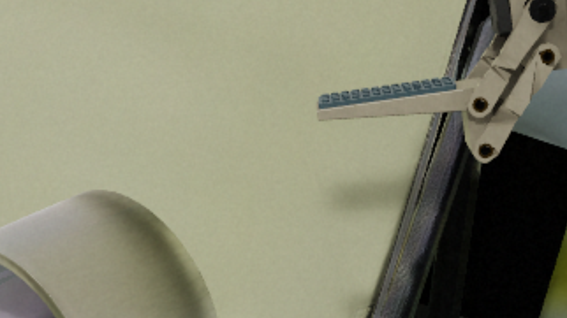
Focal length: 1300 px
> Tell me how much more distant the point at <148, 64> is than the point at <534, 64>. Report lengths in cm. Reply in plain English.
The depth offset of the point at <148, 64> relative to the point at <534, 64> is 36.1 centimeters.
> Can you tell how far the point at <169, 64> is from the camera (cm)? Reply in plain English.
Along the camera's viewing axis, the point at <169, 64> is 85.5 centimeters out.
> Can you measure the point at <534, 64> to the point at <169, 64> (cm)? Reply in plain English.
The point at <534, 64> and the point at <169, 64> are 40.1 centimeters apart.
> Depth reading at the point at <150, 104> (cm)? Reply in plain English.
The distance between the lens and the point at <150, 104> is 83.8 centimeters.
